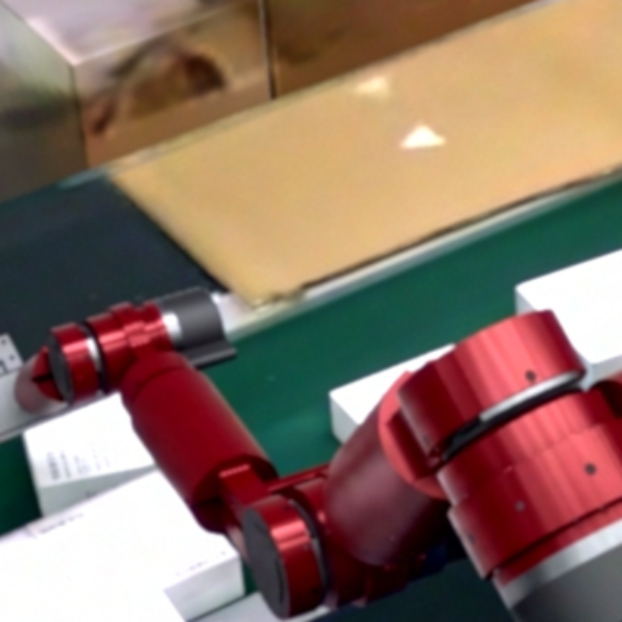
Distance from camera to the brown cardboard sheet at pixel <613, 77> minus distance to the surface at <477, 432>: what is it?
~1.26 m
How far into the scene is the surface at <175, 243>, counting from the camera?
~2.44 m
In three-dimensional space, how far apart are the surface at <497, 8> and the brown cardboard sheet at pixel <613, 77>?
~0.76 m
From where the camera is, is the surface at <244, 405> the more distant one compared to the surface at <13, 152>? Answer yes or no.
no
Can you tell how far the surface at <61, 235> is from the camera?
~2.47 m
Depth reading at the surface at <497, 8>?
~3.35 m
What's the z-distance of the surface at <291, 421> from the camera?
~2.20 m
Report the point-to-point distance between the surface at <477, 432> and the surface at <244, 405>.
~0.89 m
